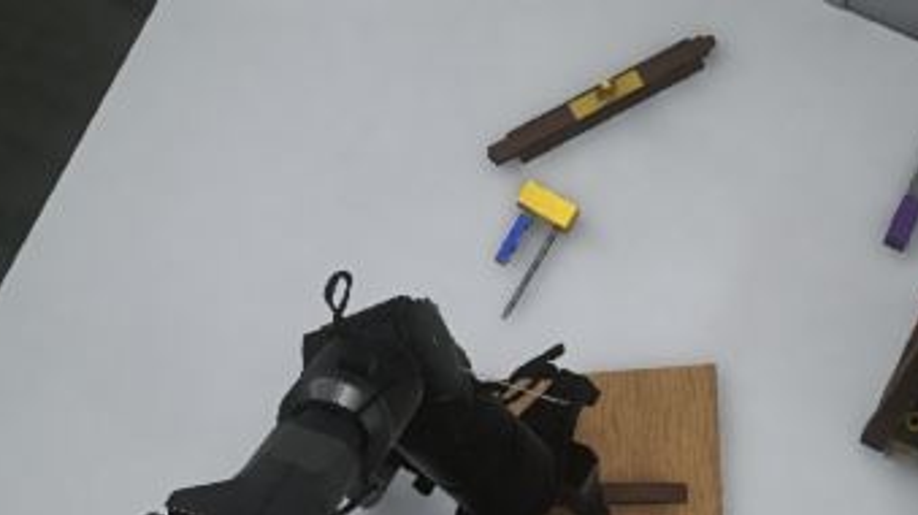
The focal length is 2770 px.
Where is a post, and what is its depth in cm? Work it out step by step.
Position in the image: (572, 123)
Opposite edges: (490, 161), (717, 41)
Span in pixels = √((717 − 490)² + (161 − 41)²) = 257 px
True span ≈ 16.3 cm
Depth = focal length × true span / span in pixels = 2770 × 16.3 / 257 = 175.7 cm
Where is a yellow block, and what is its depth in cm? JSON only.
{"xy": [545, 201], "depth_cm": 170.5}
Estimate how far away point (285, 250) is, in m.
1.711
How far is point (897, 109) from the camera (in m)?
1.748
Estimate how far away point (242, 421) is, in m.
1.683
